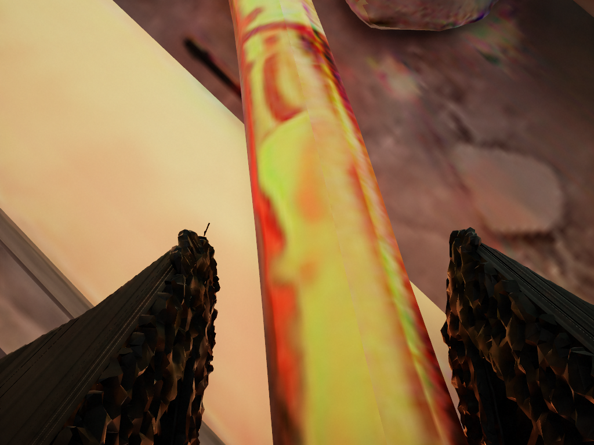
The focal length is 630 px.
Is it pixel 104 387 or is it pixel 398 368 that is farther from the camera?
pixel 398 368

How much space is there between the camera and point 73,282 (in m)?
0.135

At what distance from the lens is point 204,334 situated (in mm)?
101

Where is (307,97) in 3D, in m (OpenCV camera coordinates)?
(0.003, -0.029, 0.148)

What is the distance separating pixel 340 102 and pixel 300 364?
2.82 inches

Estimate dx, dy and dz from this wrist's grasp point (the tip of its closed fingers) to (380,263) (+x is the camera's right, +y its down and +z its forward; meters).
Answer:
(0.009, 0.000, 0.004)

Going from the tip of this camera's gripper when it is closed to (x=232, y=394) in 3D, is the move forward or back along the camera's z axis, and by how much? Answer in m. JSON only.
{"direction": "forward", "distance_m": 0.024}

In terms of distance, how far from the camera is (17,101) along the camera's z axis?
0.151 metres

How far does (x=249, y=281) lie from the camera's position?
0.477ft

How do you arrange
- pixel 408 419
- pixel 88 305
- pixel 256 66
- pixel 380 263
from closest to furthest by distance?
pixel 408 419 < pixel 380 263 < pixel 88 305 < pixel 256 66

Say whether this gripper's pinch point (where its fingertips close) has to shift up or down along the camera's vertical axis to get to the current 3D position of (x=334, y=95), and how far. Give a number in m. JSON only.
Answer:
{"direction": "up", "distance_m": 0.038}

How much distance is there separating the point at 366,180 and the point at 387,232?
14 millimetres

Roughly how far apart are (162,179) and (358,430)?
8.4 cm

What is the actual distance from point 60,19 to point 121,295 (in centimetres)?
11.5

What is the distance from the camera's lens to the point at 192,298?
0.302 ft

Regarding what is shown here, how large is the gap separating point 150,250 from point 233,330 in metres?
0.026

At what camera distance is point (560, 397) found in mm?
65

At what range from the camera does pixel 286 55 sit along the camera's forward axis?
0.161 meters

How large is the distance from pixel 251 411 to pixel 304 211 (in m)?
0.044

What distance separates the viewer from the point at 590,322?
2.68 inches

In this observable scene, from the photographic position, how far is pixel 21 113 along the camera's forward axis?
0.150 meters

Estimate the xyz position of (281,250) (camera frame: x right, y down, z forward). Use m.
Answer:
(-0.003, 0.005, 0.121)

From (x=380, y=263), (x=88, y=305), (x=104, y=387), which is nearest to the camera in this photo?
(x=104, y=387)

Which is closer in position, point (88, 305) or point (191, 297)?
point (191, 297)

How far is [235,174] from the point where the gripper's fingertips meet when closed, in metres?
0.056

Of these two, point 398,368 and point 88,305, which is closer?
point 398,368

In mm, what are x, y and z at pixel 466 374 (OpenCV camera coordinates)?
(26, 23, 97)
